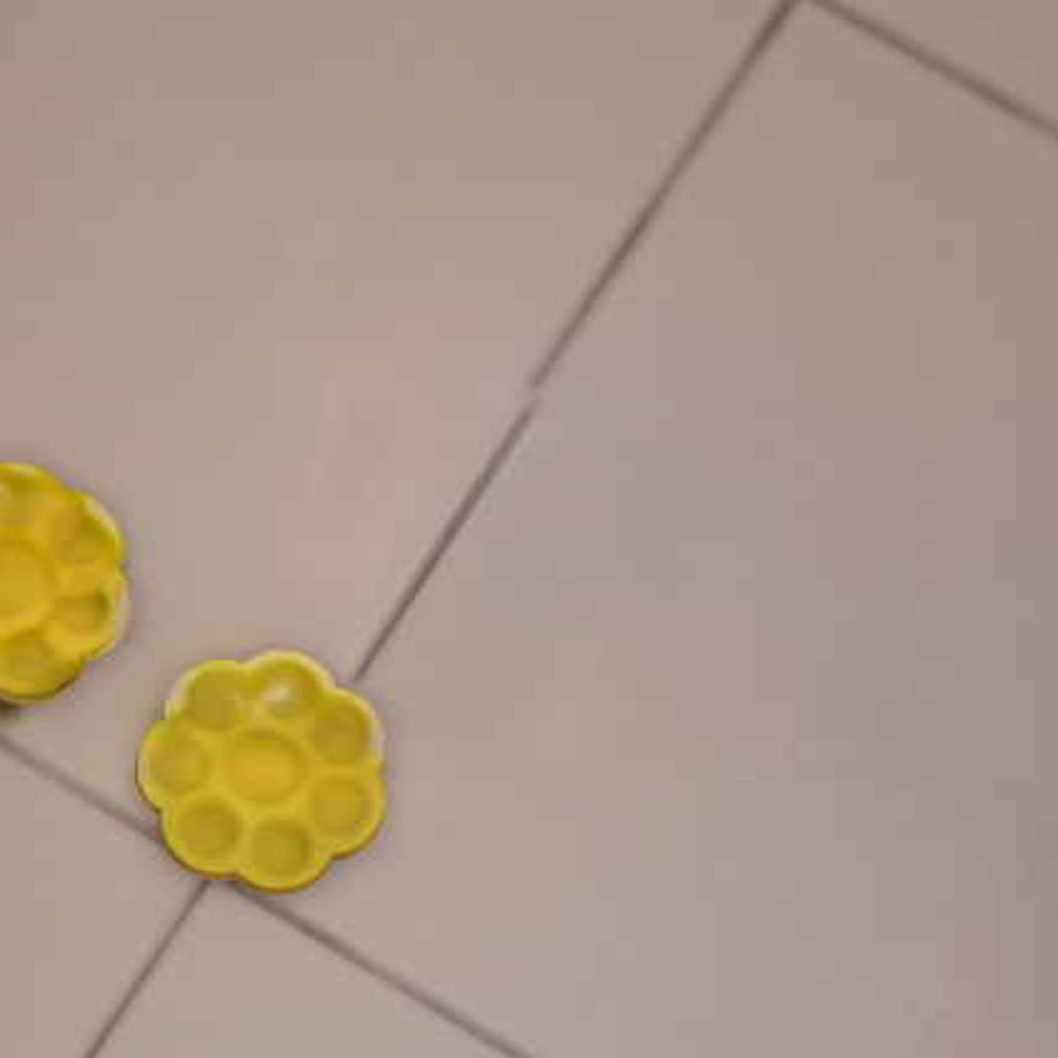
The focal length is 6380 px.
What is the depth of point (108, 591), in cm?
232.8
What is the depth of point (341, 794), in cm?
230.6
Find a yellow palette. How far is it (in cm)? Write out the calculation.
Position in the image: (306, 801)
Endpoints: (135, 772), (382, 772)
Span in the image = 382 - 135 = 247 px
Actual span ≈ 8.9 cm
Distance from the camera = focal length × actual span / span in the image = 6380 × 8.9 / 247 = 229.9 cm
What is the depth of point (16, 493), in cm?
234.5
